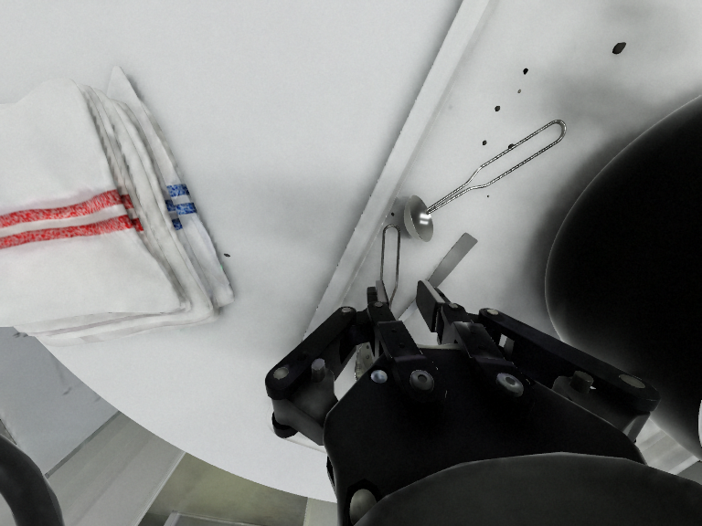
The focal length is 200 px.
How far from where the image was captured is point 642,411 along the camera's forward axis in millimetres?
66

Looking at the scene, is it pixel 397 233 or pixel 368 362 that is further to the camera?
pixel 368 362

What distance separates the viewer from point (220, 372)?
0.791 feet

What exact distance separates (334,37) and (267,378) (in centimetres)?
20.3

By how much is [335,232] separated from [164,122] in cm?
15.5

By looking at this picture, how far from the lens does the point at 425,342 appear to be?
0.211 meters

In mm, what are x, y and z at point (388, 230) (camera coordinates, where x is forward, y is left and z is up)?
(175, -32, 28)

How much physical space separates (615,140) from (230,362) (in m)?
0.397

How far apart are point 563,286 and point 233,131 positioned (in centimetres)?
26.9

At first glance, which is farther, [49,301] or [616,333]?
[49,301]

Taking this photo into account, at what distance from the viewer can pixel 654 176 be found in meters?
0.108

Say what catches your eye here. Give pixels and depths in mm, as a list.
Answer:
- metal utensil (466,242): 174 mm
- small steel utensil (420,215): 169 mm

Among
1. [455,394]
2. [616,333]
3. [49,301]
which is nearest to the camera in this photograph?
[455,394]

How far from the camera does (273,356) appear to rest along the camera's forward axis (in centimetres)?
23.0

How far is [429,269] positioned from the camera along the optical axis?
0.607 feet

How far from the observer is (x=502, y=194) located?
162mm

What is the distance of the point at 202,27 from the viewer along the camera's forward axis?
0.138m

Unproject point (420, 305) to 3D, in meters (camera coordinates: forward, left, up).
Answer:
(0.153, -0.052, -0.032)
